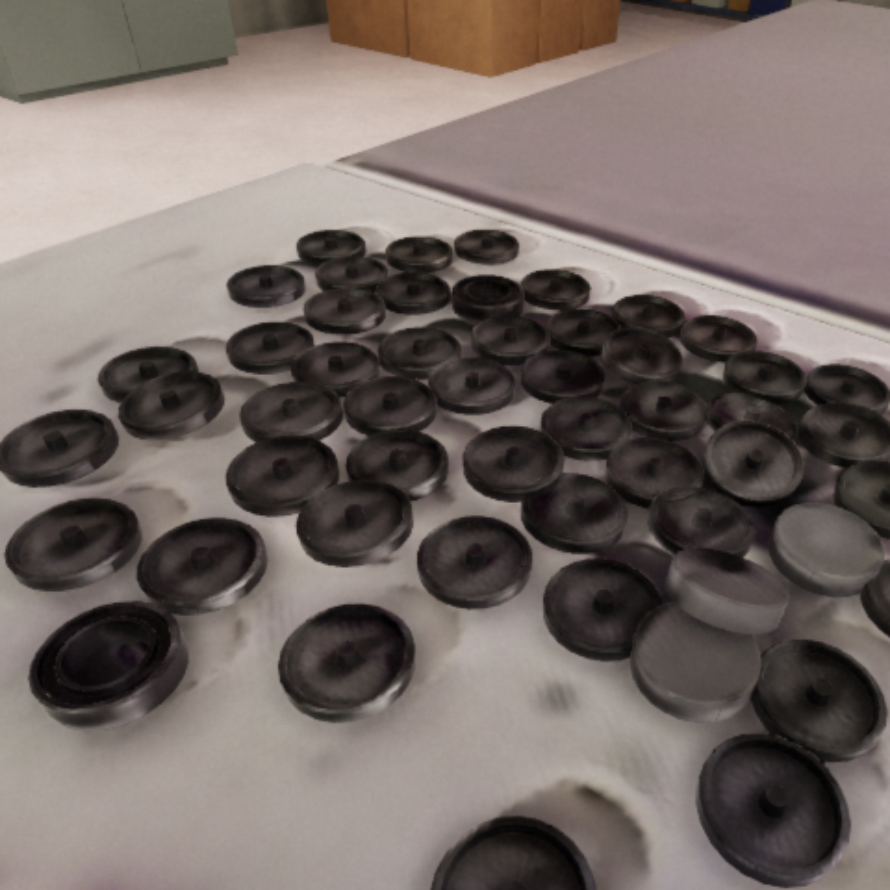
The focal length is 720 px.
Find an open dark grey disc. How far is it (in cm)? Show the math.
Pixel: (742, 458)
Edge pixels: (708, 441), (796, 485)
Size in pixels = sqrt((796 - 708)^2 + (485 - 441)^2) = 98 px
True size: about 3.4 cm
Distance from the camera = focal length * true size / size in pixels = 720 * 3.4 / 98 = 25.0 cm
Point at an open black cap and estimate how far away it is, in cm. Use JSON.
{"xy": [86, 534], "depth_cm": 21.5}
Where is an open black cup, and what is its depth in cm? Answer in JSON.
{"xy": [141, 666], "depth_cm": 17.7}
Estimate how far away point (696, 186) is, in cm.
49.7
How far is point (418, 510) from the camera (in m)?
0.236
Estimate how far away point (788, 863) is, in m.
0.158
